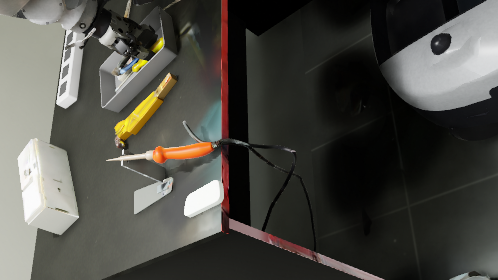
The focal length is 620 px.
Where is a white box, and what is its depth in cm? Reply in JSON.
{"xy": [48, 160], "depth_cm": 139.9}
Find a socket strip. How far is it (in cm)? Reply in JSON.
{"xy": [66, 87], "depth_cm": 151.7}
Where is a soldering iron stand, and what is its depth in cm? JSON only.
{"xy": [137, 165], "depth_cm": 108.6}
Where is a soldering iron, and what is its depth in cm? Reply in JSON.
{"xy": [197, 151], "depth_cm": 101.9}
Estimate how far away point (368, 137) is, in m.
1.823
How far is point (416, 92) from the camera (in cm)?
135.1
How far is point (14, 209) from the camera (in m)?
2.572
